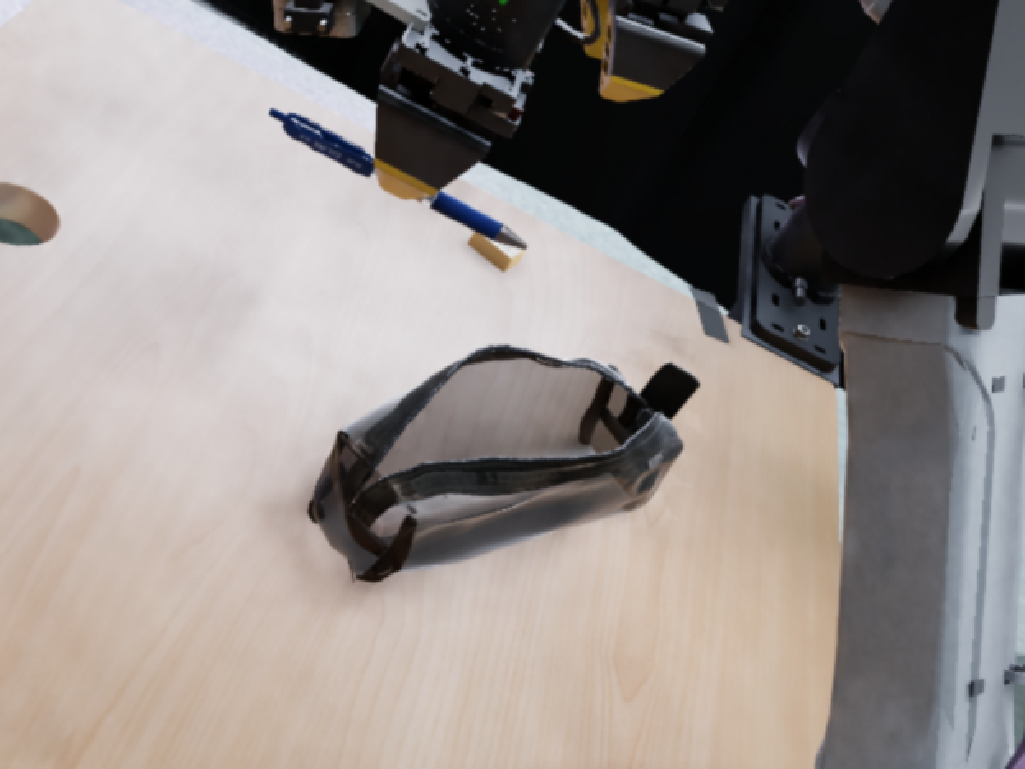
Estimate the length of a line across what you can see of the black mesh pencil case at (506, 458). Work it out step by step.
True size ≈ 9.9 cm
Edges: (474, 351), (531, 540)
Size in the image = √((531 − 474)² + (540 − 351)²) = 197 px
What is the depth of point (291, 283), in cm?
80.0
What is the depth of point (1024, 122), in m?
0.444
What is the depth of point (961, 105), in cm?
43.1
